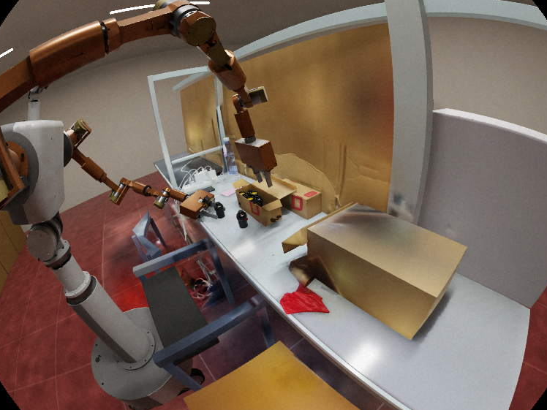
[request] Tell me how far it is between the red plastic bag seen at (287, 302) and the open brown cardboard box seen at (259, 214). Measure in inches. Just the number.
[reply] 15.5
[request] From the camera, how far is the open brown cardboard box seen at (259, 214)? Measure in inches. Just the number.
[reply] 32.9
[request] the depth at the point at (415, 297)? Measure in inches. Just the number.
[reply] 13.2
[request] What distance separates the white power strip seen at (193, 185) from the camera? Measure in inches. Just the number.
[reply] 48.3
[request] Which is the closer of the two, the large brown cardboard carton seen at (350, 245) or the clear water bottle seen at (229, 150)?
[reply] large brown cardboard carton
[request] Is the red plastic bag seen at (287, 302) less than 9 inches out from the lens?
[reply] no
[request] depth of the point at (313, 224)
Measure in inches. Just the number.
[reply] 21.9
